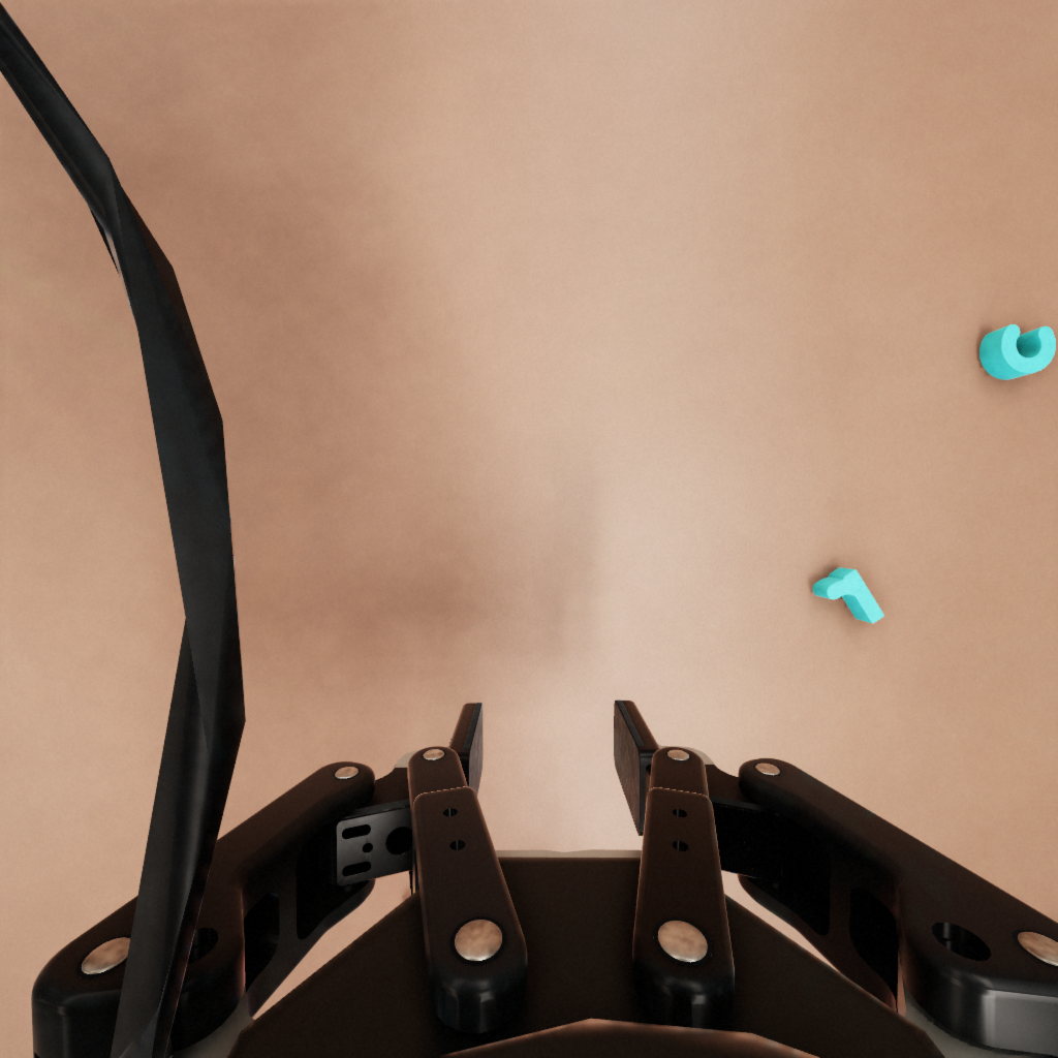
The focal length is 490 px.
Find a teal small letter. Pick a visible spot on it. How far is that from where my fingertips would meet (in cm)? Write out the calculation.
Where the fingertips would meet: at (548, 728), depth ≈ 16.2 cm
Teal small letter: at (868, 611), depth ≈ 21.8 cm
Ahead = object depth - fingertip depth = 21.8 - 16.2 = 5.6 cm
Right of the fingertips ≈ 14.4 cm
Down from the fingertips ≈ -2.9 cm
Total distance = √(ahead² + right² + down²) = √(5.6² + 14.4² + (-2.9)²) = 15.7 cm
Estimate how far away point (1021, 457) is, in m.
0.231
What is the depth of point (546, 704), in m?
0.224
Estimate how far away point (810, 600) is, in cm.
22.8
